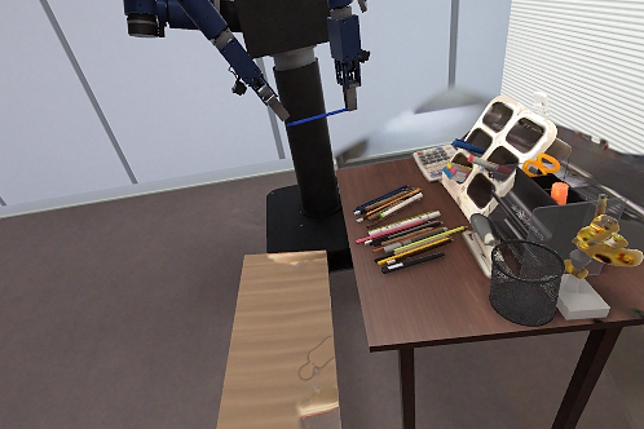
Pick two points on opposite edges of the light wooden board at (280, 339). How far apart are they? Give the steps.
True size ≈ 27.2 cm
Endpoints: (231, 339), (333, 339)
Size in pixels = 333 − 231 = 102 px
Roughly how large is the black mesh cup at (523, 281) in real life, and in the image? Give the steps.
True size ≈ 12.6 cm
Endpoints: (514, 322), (532, 241)
Size in pixels = √((532 − 514)² + (322 − 241)²) = 83 px
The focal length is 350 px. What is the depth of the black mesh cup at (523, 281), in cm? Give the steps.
Depth = focal length × true size ÷ size in pixels = 350 × 12.6 ÷ 83 = 53.1 cm
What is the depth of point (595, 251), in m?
0.462
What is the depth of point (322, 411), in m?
0.724
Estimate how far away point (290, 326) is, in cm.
92.6
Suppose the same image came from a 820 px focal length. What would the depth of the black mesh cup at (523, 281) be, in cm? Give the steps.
Depth = focal length × true size ÷ size in pixels = 820 × 12.6 ÷ 83 = 124.5 cm
